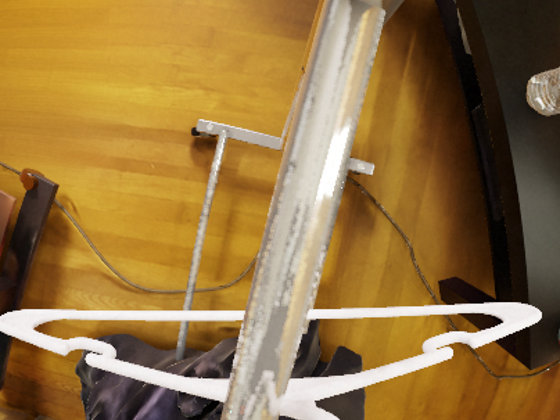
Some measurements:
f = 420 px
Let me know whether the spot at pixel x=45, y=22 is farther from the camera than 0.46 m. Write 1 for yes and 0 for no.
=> 1
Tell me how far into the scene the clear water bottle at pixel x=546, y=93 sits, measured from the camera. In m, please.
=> Roughly 0.460 m from the viewpoint.
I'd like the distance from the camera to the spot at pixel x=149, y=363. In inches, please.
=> I'd estimate 34.4 in.
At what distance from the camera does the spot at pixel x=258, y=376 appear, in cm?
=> Its depth is about 11.0 cm.
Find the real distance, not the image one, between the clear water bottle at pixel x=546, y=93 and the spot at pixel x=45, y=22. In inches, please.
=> Somewhere around 44.3 in.
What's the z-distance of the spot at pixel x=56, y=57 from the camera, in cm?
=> Its depth is about 94.4 cm.
